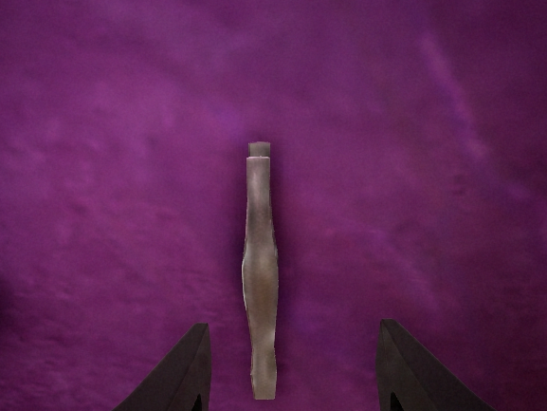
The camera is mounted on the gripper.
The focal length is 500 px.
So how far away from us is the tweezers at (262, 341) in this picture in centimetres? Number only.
13.7
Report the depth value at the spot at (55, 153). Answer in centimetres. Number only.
11.6
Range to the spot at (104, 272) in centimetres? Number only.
13.2
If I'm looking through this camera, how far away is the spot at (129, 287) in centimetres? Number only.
13.4
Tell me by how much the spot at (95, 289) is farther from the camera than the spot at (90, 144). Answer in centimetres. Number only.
2.1
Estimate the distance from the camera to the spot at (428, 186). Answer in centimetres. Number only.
11.8
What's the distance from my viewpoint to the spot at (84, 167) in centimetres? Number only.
11.7
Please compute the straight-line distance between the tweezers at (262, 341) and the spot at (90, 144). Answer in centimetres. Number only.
6.8
